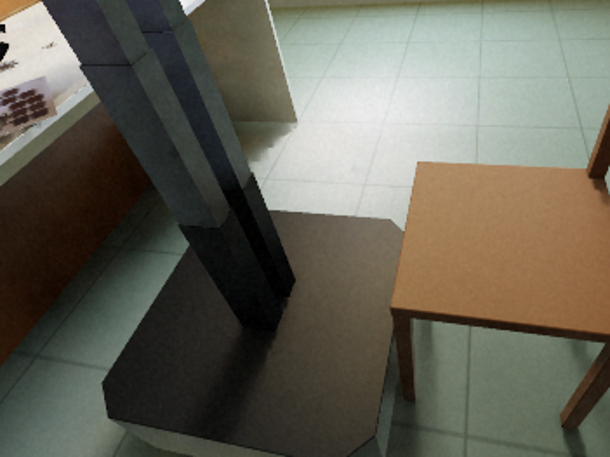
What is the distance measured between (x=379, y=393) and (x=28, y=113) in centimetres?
83.4

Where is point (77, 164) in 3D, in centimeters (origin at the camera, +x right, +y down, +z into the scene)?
(-76.8, -22.5, 156.4)

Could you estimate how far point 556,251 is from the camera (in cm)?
70.3

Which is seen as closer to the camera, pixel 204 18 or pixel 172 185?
pixel 172 185

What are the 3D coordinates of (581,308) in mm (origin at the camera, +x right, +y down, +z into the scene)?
(458, 134, 623)

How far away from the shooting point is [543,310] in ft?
2.093

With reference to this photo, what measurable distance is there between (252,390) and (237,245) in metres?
0.321

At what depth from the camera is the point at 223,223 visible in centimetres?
72.1

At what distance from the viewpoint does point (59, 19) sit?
19.61 inches

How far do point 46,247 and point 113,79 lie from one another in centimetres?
115.5

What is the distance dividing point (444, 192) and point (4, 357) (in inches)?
54.80

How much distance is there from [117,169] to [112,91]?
49.72 inches

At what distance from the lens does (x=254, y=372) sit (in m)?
0.909

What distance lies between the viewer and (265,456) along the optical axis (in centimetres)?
83.0

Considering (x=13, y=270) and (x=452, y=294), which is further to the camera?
(x=13, y=270)

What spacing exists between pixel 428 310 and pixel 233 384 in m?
0.451

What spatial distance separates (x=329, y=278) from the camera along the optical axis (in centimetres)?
102.6

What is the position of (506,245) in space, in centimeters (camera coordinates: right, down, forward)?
(38.8, 3.5, 73.7)

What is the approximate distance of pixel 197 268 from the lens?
1.149 metres

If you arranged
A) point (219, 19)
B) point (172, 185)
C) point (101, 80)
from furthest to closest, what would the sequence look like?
1. point (219, 19)
2. point (172, 185)
3. point (101, 80)

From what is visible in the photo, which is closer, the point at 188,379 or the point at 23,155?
the point at 188,379

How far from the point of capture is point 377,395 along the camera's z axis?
81.1cm

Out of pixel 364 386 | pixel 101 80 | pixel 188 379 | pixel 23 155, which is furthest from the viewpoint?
pixel 23 155
